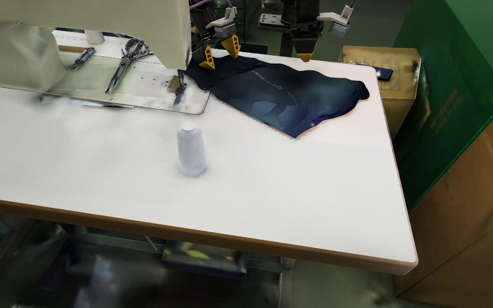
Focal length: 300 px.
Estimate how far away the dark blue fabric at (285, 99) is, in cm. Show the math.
Physical span ≈ 39.3 cm
Edges: (193, 79), (346, 113)
Span in the image = √((346 - 193)² + (113 - 79)²) = 157 px
Distance = focal length × physical span / span in the image = 300 × 39.3 / 157 = 75.1 cm
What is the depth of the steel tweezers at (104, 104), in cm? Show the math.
Physical span ≈ 11.6 cm
Edges: (82, 103), (132, 106)
Span in the image = √((132 - 82)² + (106 - 103)²) = 50 px
Distance = focal length × physical span / span in the image = 300 × 11.6 / 50 = 69.6 cm
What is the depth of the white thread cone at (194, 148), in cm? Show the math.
Physical span ≈ 4.9 cm
Edges: (178, 150), (205, 148)
Span in the image = √((205 - 178)² + (150 - 148)²) = 27 px
Distance = focal length × physical span / span in the image = 300 × 4.9 / 27 = 54.4 cm
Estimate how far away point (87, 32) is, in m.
0.860
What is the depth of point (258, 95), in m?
0.751
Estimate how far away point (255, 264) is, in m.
1.214
